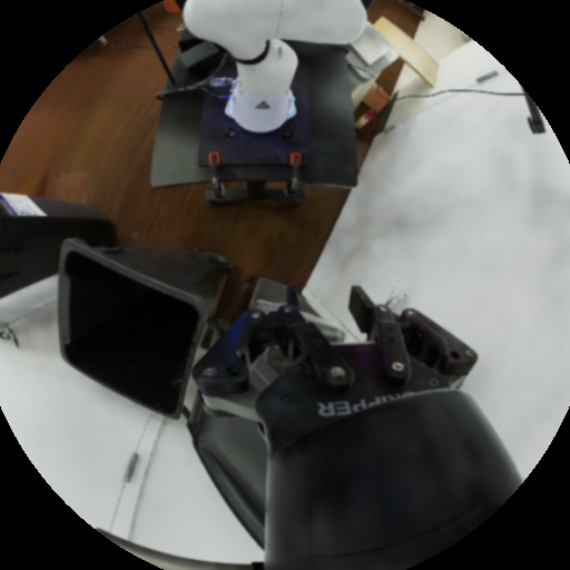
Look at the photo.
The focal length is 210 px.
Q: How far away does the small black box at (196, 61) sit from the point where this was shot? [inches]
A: 13.1
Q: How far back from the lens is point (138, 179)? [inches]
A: 42.6
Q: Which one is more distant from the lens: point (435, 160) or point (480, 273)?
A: point (435, 160)
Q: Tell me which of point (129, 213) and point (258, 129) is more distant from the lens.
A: point (129, 213)
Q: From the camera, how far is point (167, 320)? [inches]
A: 43.5
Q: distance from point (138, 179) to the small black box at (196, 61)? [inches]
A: 41.4
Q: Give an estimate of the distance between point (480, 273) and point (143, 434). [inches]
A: 45.4
